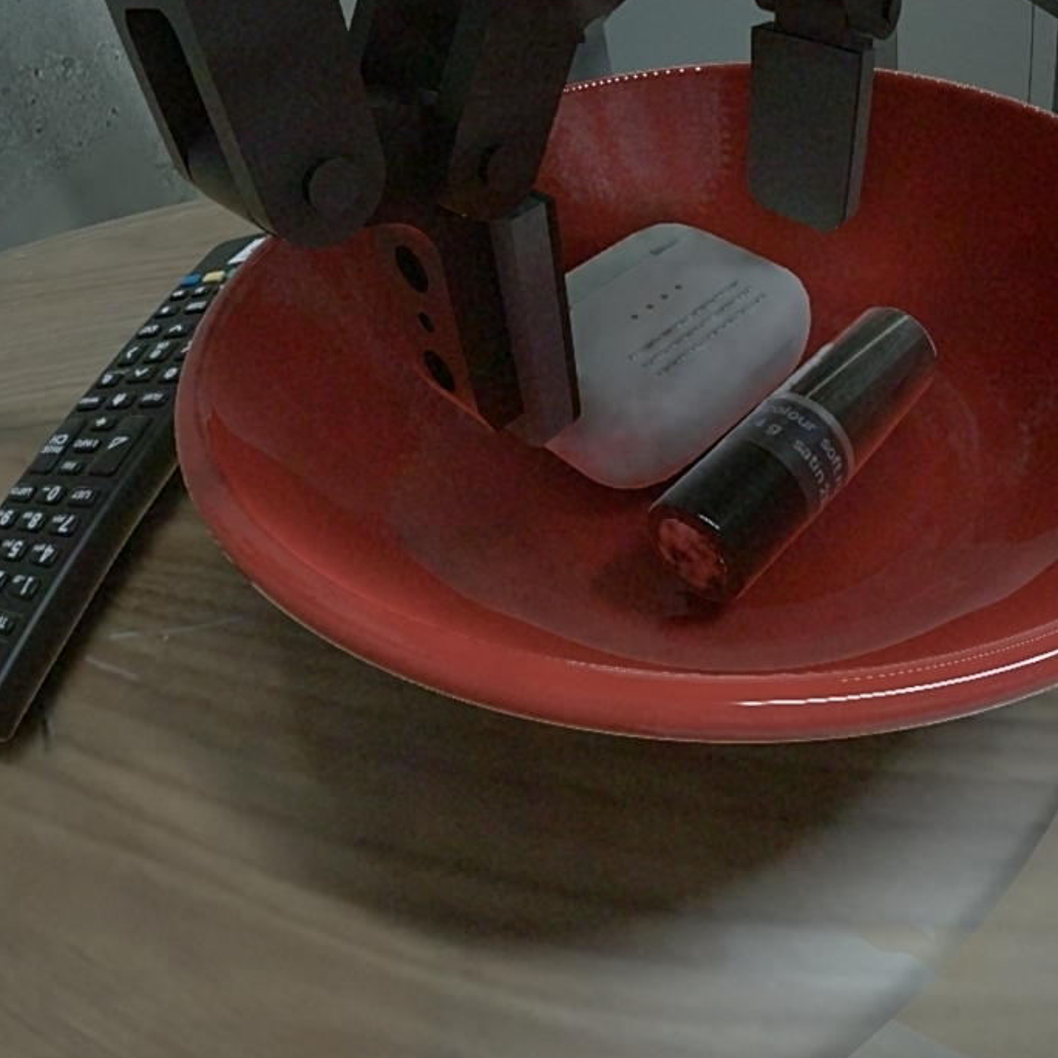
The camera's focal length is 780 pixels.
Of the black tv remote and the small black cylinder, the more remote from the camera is the black tv remote.
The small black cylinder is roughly 0.018 m across.
